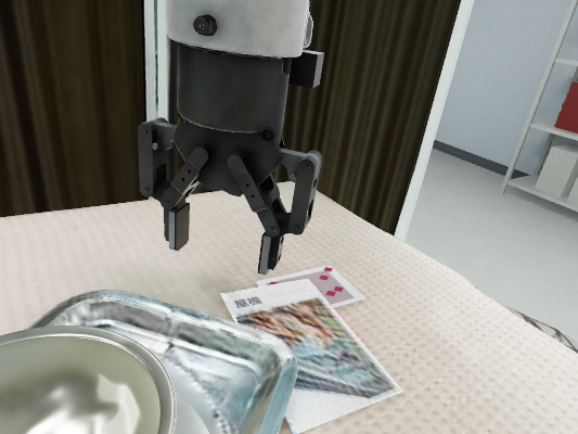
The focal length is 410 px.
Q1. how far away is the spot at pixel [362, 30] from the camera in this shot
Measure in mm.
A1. Roughly 850mm

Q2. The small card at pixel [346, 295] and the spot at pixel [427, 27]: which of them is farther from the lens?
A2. The spot at pixel [427, 27]

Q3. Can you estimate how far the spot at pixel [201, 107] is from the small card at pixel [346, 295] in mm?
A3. Roughly 232mm

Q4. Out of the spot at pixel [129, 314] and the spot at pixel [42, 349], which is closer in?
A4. The spot at pixel [42, 349]

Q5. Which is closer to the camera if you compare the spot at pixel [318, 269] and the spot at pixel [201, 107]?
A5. The spot at pixel [201, 107]

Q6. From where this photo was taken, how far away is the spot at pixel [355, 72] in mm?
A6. Roughly 886mm

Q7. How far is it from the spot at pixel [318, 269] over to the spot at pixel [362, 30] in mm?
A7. Roughly 613mm

